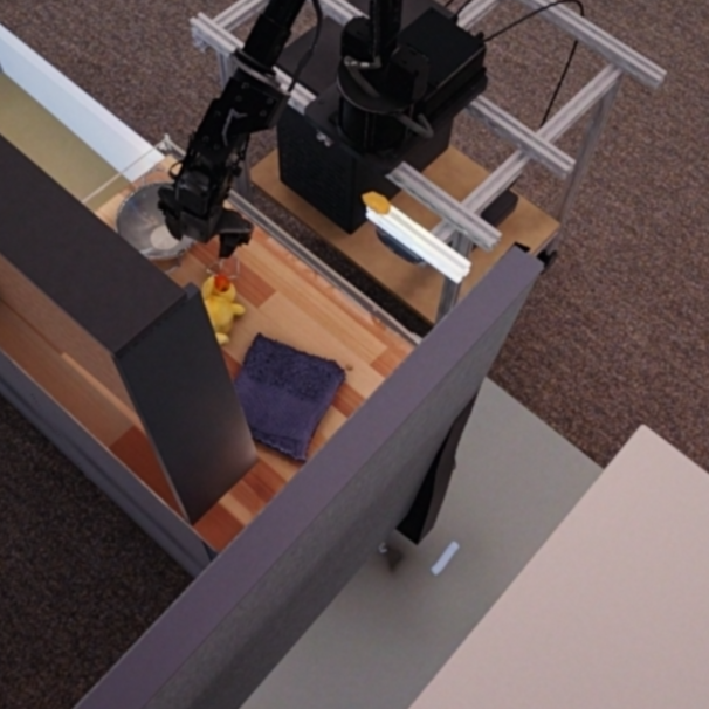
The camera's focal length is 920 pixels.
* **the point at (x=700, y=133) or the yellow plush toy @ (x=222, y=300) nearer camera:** The yellow plush toy @ (x=222, y=300)
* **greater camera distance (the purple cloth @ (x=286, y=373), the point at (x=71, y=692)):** The point at (x=71, y=692)
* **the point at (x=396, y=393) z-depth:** 0.67 m
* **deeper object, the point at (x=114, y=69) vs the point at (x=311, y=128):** The point at (x=114, y=69)
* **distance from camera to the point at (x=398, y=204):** 1.50 m
